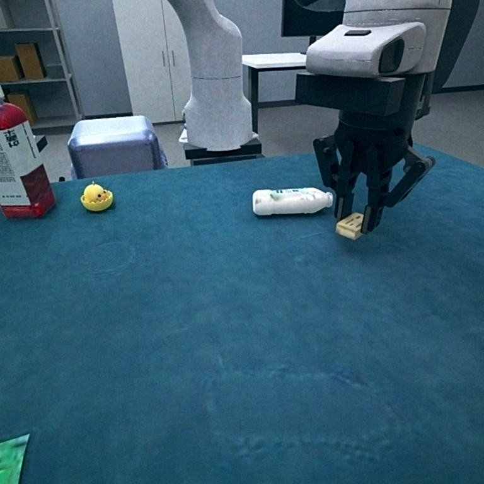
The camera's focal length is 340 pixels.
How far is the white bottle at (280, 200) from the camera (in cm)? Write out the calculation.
True size ~ 12.0 cm
Opposite edges: (252, 202), (332, 199)
Size in pixels = sqrt((332 - 252)**2 + (202 - 199)**2) = 80 px
Depth = focal length * true size / size in pixels = 340 * 12.0 / 80 = 51.0 cm
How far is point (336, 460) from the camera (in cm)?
22.8
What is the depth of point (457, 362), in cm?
29.1
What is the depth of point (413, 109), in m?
0.32
